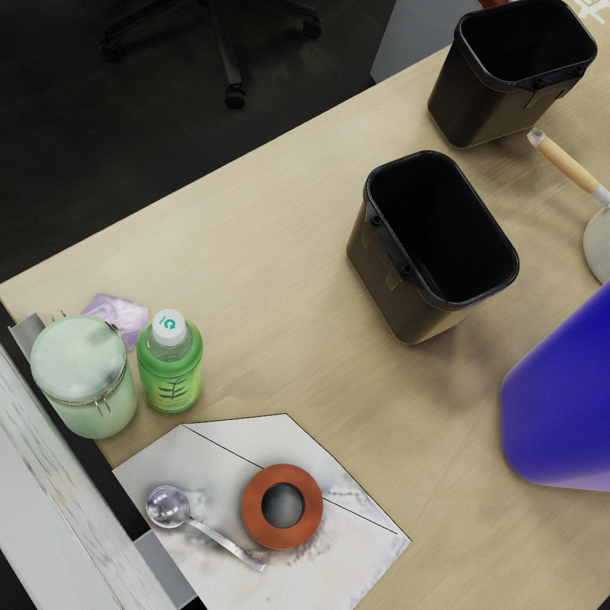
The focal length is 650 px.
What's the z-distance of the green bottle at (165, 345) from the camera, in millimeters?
606
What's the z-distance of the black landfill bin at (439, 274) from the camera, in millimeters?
888
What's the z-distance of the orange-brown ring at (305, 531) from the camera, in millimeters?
722
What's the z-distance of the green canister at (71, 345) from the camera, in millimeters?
610
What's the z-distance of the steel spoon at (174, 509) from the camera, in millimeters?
724
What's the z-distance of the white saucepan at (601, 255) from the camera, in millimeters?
919
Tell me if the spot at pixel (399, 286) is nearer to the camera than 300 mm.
No.
